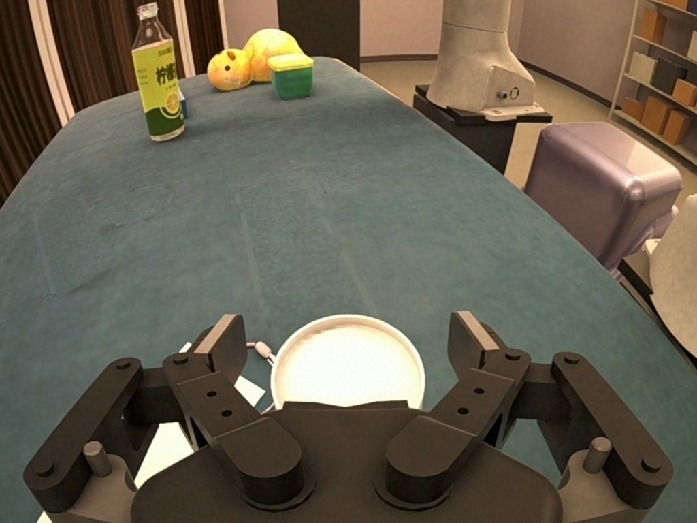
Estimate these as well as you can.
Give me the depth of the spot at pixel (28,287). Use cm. 27.0 cm
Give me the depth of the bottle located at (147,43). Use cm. 37.6 cm
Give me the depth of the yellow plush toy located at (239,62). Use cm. 63.4 cm
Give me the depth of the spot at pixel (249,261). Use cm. 29.4 cm
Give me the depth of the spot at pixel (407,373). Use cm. 12.5 cm
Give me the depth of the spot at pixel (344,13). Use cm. 130.0 cm
